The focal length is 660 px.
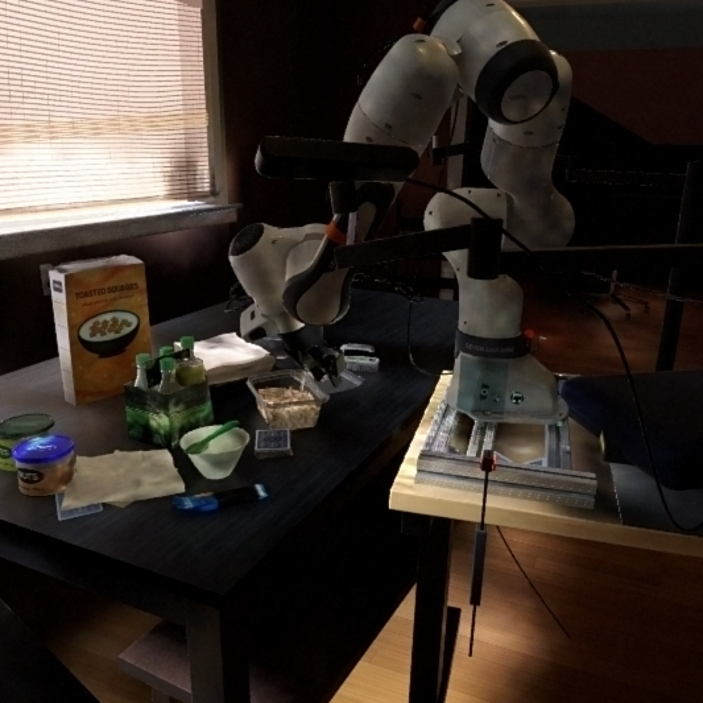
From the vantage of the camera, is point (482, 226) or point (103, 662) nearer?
point (482, 226)

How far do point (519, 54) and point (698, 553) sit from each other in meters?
0.705

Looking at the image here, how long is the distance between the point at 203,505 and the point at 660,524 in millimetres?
675

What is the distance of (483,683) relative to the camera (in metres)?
1.643

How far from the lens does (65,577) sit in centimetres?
102.0

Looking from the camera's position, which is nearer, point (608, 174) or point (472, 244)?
point (472, 244)

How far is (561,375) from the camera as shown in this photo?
1.415m

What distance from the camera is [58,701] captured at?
1.033 meters

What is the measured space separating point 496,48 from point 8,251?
1863mm

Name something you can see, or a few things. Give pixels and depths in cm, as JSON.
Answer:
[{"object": "green cardboard bottle carrier", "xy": [189, 406], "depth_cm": 124.5}, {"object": "cereal box", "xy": [116, 318], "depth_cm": 146.5}, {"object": "beige napkins", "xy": [129, 483], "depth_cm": 109.6}, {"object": "tub", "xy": [57, 472], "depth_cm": 107.0}, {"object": "snack packet", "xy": [256, 493], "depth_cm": 106.2}]

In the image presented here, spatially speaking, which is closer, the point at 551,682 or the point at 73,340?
the point at 73,340

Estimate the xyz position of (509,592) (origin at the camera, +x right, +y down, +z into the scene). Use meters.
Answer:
(0.483, 0.735, 1.979)

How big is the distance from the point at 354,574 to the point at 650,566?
1.242 metres

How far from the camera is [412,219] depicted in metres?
3.012

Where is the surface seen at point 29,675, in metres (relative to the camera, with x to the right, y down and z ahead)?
(-0.520, 0.525, 1.082)

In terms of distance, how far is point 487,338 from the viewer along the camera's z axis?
3.707 feet

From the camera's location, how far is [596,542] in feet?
7.322

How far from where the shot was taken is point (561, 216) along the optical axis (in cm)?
106.9
